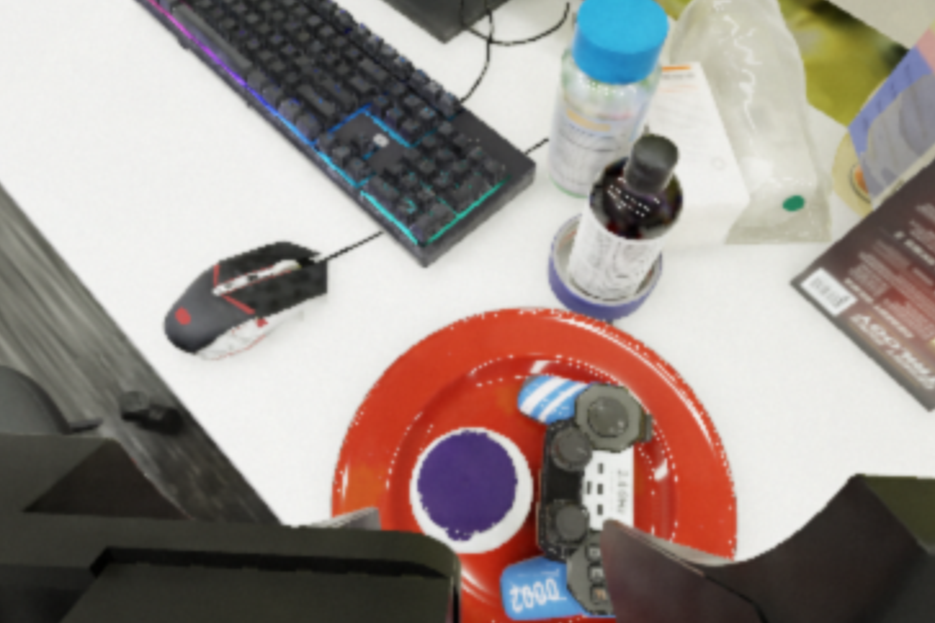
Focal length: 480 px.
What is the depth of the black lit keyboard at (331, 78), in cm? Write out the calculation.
Physical size ≈ 13.0 cm
Edge pixels: (279, 136), (373, 33)
Size in pixels = √((373 - 279)² + (136 - 33)²) = 139 px
Distance from the camera = focal length · physical size / size in pixels = 480 · 13.0 / 139 = 44.9 cm
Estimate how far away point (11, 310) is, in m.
1.15
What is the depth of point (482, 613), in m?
0.30
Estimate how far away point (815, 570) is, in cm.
6.0
